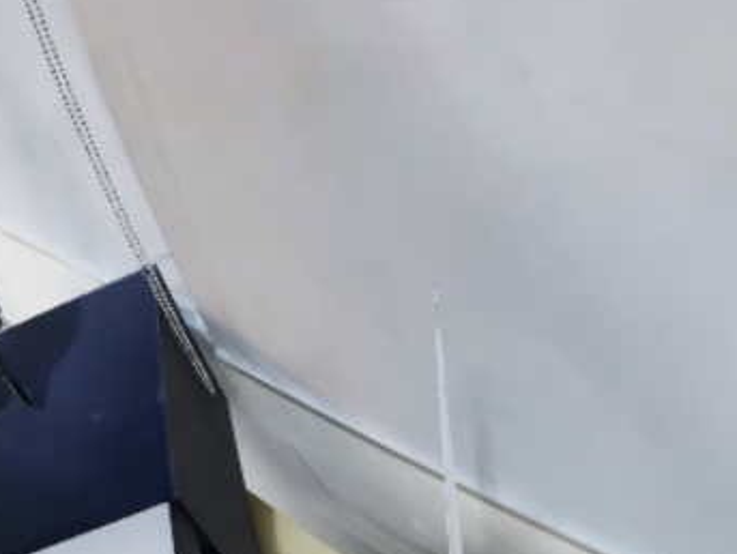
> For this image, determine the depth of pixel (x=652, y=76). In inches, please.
9.1 in.
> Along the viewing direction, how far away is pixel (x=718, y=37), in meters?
0.203 m.
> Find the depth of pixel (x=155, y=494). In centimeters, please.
47.9 cm.
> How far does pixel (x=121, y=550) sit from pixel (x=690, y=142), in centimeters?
51.4 cm.
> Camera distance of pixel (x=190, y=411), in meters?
0.661 m.
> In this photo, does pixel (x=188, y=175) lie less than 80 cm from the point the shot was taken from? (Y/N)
Y.
